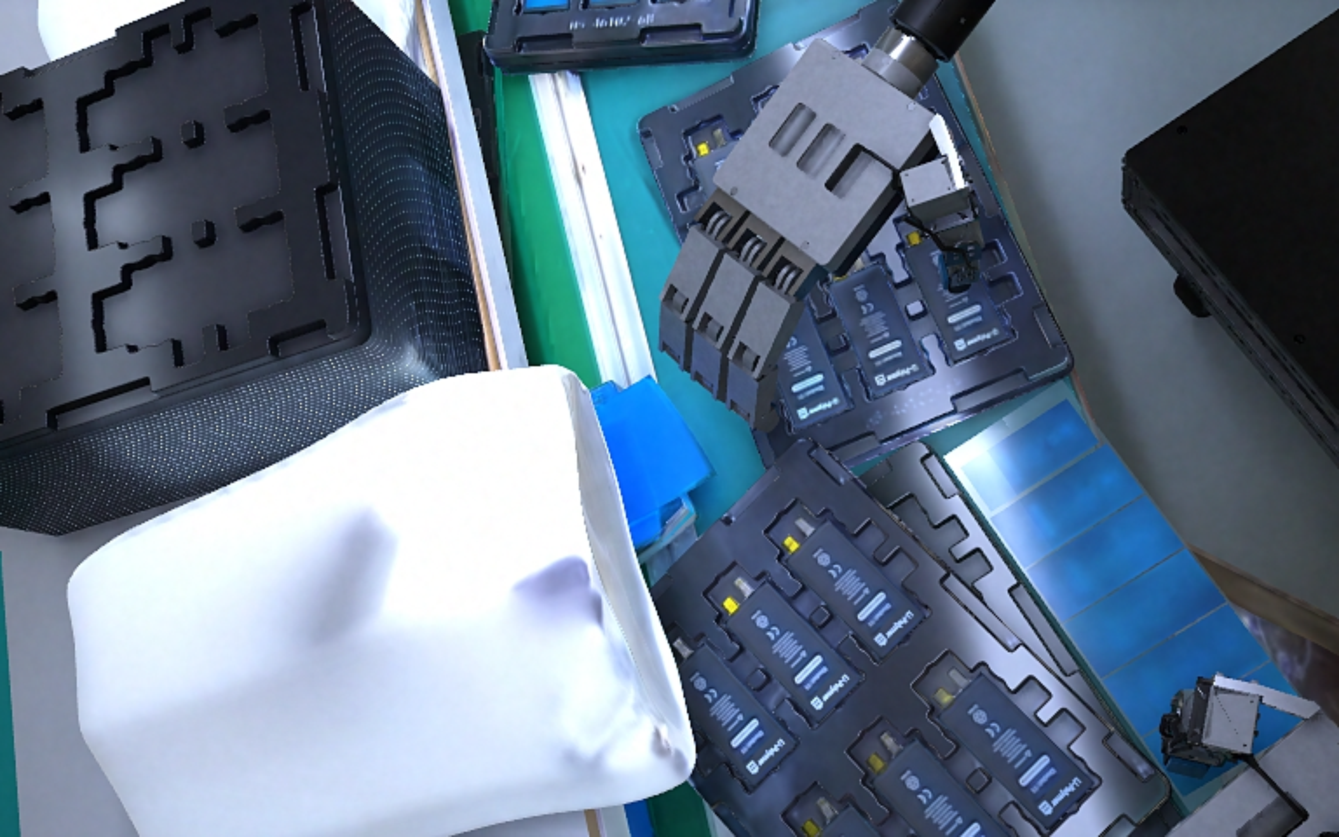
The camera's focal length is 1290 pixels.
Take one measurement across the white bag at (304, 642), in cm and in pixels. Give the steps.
Real size ≈ 32.0 cm
Edges: (76, 694), (639, 567)
Apparent size = √((639 − 76)² + (694 − 567)²) = 577 px
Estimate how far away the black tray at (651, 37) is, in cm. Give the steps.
Real size ≈ 23.4 cm
Edges: (486, 34), (751, 34)
Apparent size = 751 − 486 = 265 px
Distance from the camera = focal length × real size / apparent size = 1290 × 23.4 / 265 = 113.9 cm
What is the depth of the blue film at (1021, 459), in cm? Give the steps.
Real size ≈ 8.9 cm
Edges: (976, 489), (1082, 420)
Apparent size = √((1082 − 976)² + (489 − 420)²) = 126 px
Distance from the camera = focal length × real size / apparent size = 1290 × 8.9 / 126 = 91.1 cm
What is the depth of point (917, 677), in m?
0.87
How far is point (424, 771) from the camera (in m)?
0.68
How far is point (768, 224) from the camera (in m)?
0.82
